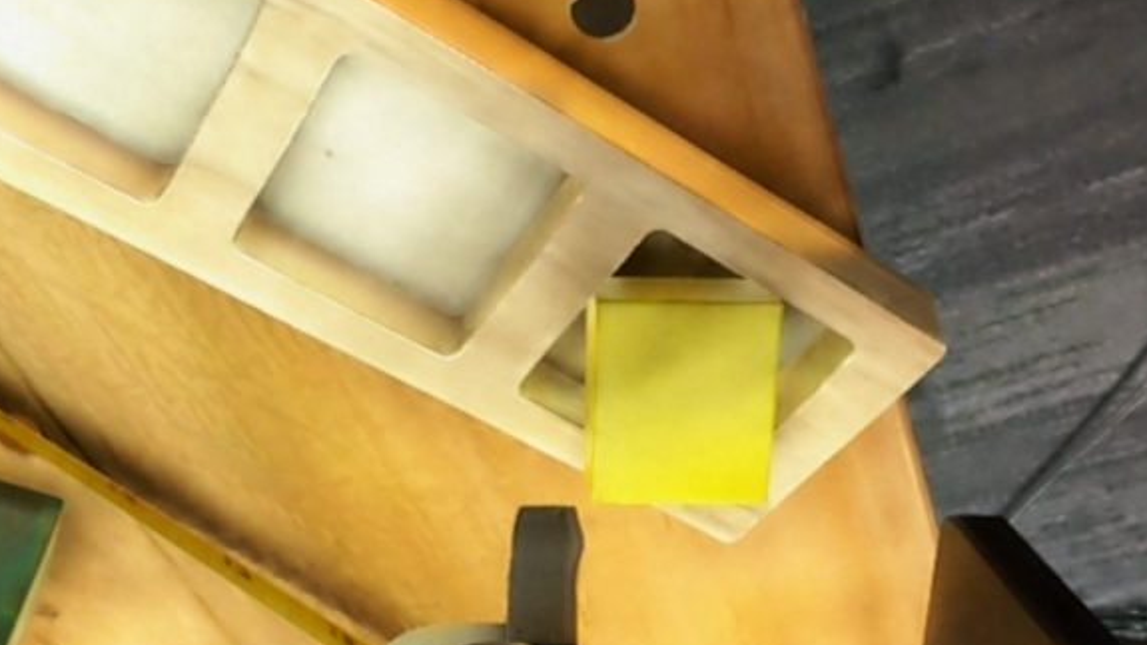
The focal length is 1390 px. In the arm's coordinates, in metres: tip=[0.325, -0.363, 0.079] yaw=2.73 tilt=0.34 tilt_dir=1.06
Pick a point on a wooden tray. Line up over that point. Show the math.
Wooden tray: pixel (194, 10)
Going straight down, the gripper lands at: (720, 320)
Offset right in the picture ~ -0.077 m
Offset up in the picture ~ 0.038 m
Picture right, in the arm's axes = (cos(yaw), sin(yaw)) = (cos(2.73), sin(2.73)) = (-0.916, 0.400)
Picture up, in the arm's axes = (-sin(yaw), cos(yaw)) = (-0.400, -0.916)
Move = offset right * picture right + offset up * picture up = -0.077 * (-0.916, 0.400) + 0.038 * (-0.400, -0.916) = (0.055, -0.066) m
Target = tip + move = (0.325, -0.363) + (0.055, -0.066) = (0.380, -0.429) m
Length of the move = sqrt(0.055**2 + (-0.066)**2) = 0.086 m
Lined up before moving (within 0.02 m)? 0.086 >= 0.02, so no
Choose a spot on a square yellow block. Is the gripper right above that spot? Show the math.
Square yellow block: pixel (665, 430)
Going straight down, the gripper lands at: (720, 320)
Offset right in the picture ~ -0.007 m
Offset up in the picture ~ -0.016 m
Picture right, in the arm's axes = (cos(yaw), sin(yaw)) = (cos(2.73), sin(2.73)) = (-0.916, 0.400)
Picture up, in the arm's axes = (-sin(yaw), cos(yaw)) = (-0.400, -0.916)
Move = offset right * picture right + offset up * picture up = -0.007 * (-0.916, 0.400) + (-0.016) * (-0.400, -0.916) = (0.013, 0.012) m
Target = tip + move = (0.325, -0.363) + (0.013, 0.012) = (0.338, -0.351) m
Length of the move = sqrt(0.013**2 + 0.012**2) = 0.018 m
Lined up (within 0.02 m)? 0.018 < 0.02, so yes
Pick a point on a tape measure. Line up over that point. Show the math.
Tape measure: pixel (330, 636)
Going straight down, the gripper lands at: (720, 320)
Offset right in the picture ~ -0.065 m
Offset up in the picture ~ -0.081 m
Picture right, in the arm's axes = (cos(yaw), sin(yaw)) = (cos(2.73), sin(2.73)) = (-0.916, 0.400)
Picture up, in the arm's axes = (-sin(yaw), cos(yaw)) = (-0.400, -0.916)
Move = offset right * picture right + offset up * picture up = -0.065 * (-0.916, 0.400) + (-0.081) * (-0.400, -0.916) = (0.092, 0.048) m
Target = tip + move = (0.325, -0.363) + (0.092, 0.048) = (0.417, -0.315) m
Length of the move = sqrt(0.092**2 + 0.048**2) = 0.104 m
Lined up before moving (within 0.02 m)? 0.104 >= 0.02, so no
